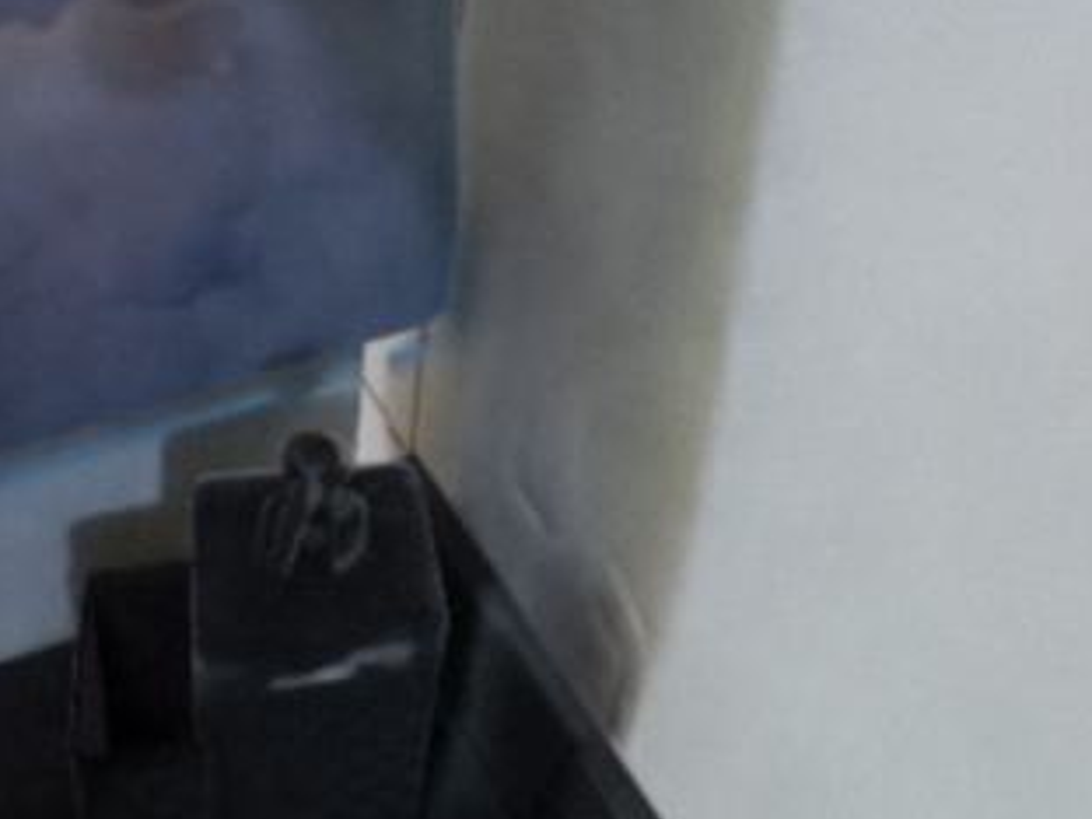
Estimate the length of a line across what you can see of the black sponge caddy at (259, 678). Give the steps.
True size ≈ 11.7 cm
Edge pixels: (74, 702), (440, 656)
Size in pixels = √((440 − 74)² + (702 − 656)²) = 369 px
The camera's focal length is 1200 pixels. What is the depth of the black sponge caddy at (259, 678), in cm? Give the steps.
Distance from the camera = focal length × true size / size in pixels = 1200 × 11.7 / 369 = 38.0 cm
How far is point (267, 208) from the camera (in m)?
0.38
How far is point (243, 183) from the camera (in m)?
0.37
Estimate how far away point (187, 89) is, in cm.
34.4
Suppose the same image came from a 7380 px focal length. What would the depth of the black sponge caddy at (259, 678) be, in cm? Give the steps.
Distance from the camera = focal length × true size / size in pixels = 7380 × 11.7 / 369 = 234.0 cm
